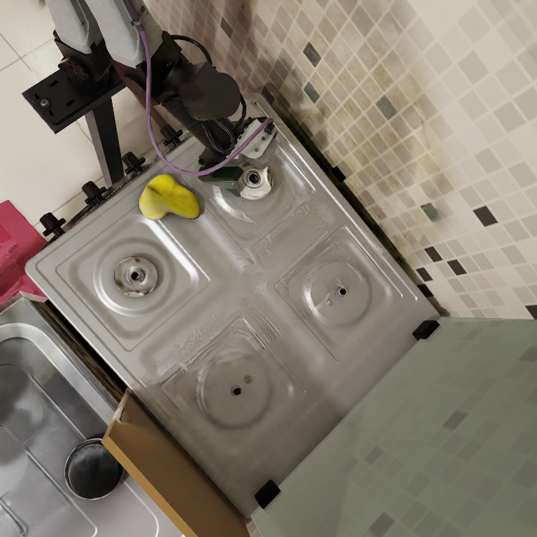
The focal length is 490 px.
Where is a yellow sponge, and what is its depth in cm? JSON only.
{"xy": [186, 203], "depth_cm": 82.5}
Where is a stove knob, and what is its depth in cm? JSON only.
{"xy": [89, 187], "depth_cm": 83.4}
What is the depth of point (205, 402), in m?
0.81
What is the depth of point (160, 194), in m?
0.82
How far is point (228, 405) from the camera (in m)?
0.82
